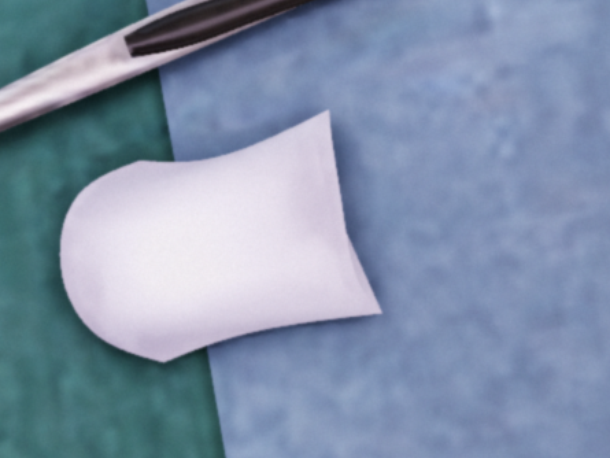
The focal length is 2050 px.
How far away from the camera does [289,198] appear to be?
24.13 inches

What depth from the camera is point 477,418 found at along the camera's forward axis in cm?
63.0

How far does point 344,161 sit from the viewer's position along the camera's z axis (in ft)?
2.092

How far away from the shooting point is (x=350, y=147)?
0.638 m

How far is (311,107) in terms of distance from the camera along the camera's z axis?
639 millimetres

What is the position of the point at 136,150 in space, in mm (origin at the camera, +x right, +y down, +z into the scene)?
(-52, -24, 633)

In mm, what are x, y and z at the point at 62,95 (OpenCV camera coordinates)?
(-73, -40, 614)

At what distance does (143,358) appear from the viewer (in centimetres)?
62.5

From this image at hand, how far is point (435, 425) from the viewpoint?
0.629 metres

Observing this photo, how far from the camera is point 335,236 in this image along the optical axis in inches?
24.12

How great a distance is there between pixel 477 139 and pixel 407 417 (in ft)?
0.294

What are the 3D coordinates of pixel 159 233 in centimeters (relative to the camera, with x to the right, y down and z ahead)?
(-4.3, 0.1, 61.0)

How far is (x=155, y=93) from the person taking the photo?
63.6 cm

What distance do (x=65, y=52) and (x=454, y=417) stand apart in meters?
0.165
